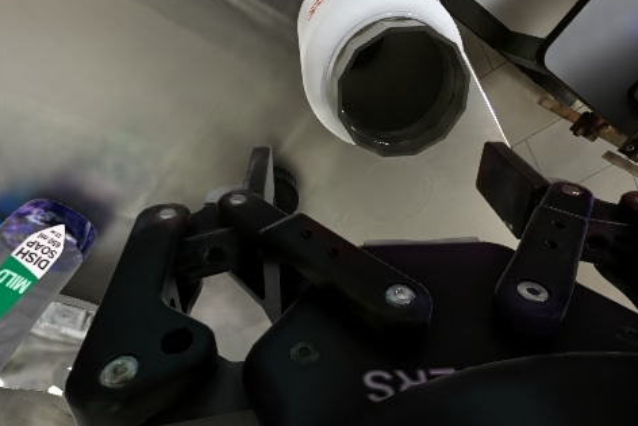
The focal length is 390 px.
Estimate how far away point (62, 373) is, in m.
0.555
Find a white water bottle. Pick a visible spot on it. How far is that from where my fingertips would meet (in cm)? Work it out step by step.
Where the fingertips would meet: at (372, 151), depth ~ 17.2 cm
White water bottle: at (381, 42), depth ~ 38.7 cm
Forward = object depth - fingertip depth = 38.7 - 17.2 = 21.5 cm
Right of the fingertips ~ 3.8 cm
Down from the fingertips ~ -12.1 cm
Total distance = sqrt(forward**2 + right**2 + down**2) = sqrt(21.5**2 + 3.8**2 + (-12.1)**2) = 25.0 cm
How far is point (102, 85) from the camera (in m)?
0.403
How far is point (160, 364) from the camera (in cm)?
6.6
